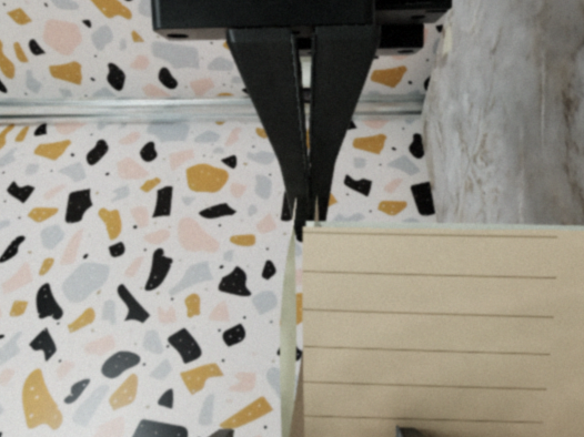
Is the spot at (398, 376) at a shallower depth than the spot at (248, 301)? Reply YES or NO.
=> YES
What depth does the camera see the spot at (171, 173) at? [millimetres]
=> 745
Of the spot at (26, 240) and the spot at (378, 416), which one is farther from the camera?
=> spot at (26, 240)
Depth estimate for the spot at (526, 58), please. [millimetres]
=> 359
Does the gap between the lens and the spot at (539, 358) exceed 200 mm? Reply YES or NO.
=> NO
